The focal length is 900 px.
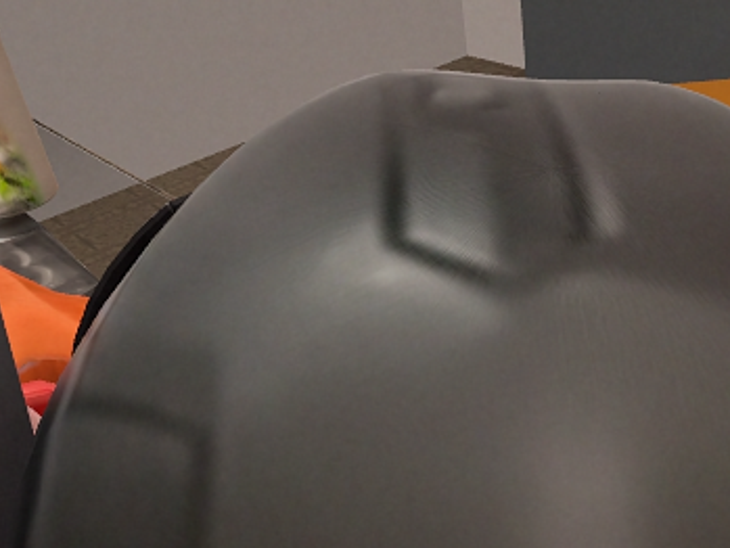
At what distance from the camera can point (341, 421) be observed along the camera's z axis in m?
0.044

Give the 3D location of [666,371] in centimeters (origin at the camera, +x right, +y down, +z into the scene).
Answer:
(1.5, 0.5, 4.3)

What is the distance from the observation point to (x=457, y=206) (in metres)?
0.057

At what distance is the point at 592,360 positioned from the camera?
4.4 cm

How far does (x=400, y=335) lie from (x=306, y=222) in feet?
0.049

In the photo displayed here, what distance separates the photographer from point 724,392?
0.042 metres

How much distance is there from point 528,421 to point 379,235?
18mm

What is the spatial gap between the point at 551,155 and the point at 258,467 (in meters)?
0.031

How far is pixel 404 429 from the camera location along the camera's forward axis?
1.67 inches

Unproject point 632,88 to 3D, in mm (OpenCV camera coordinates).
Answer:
(23, -16, 78)

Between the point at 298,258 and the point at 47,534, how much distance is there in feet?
0.068

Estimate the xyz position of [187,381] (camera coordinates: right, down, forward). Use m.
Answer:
(-0.010, 0.006, 0.050)

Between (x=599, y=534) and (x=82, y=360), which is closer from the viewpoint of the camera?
(x=599, y=534)

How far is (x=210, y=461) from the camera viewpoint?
0.148 ft

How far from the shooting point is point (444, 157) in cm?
6.4

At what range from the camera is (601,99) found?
0.243ft

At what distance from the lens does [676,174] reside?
0.059 m

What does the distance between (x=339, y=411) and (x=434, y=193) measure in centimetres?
2.0
